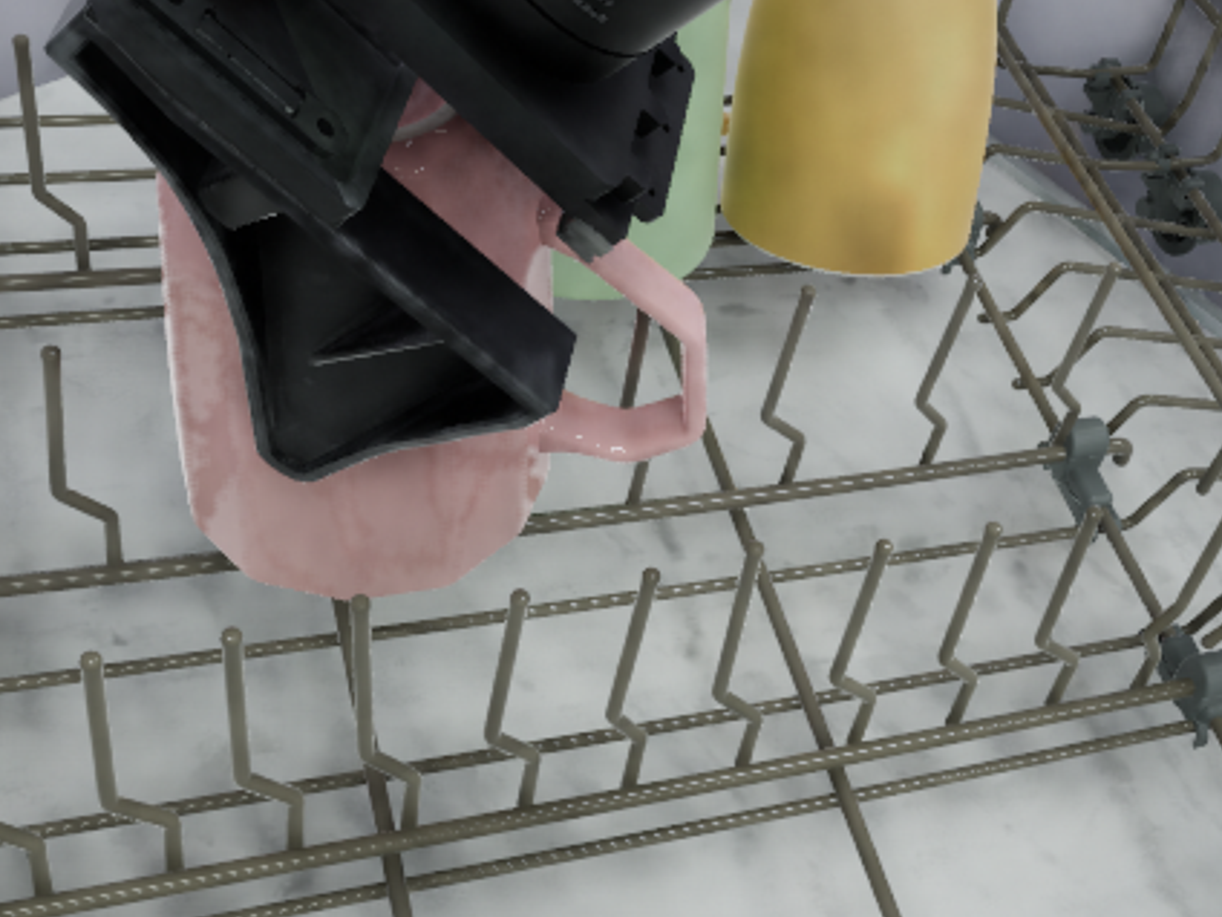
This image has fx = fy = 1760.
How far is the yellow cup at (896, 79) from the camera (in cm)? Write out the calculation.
Actual size ≈ 7.6 cm
Endpoints: (740, 54), (991, 95)
Size in the image = sqrt((991 - 740)^2 + (95 - 54)^2) = 254 px
Distance from the camera = focal length * actual size / size in the image = 1760 * 7.6 / 254 = 52.7 cm
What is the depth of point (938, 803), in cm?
47.9
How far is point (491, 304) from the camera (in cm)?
30.8
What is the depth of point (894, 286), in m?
0.613
